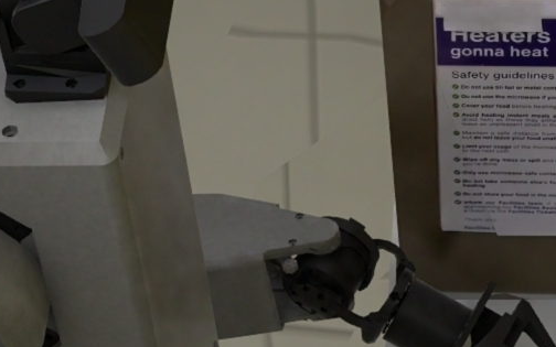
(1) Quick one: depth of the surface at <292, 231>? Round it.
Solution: Approximately 6 ft.
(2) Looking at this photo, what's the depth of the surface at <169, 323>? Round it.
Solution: Around 5 ft.
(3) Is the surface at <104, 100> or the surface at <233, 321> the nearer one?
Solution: That would be the surface at <104, 100>.
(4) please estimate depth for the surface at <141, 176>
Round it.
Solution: Approximately 5 ft.
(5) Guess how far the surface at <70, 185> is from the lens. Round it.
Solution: The surface at <70, 185> sits about 4 ft away.
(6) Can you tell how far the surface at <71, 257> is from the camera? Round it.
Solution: Roughly 4 ft from the viewpoint.
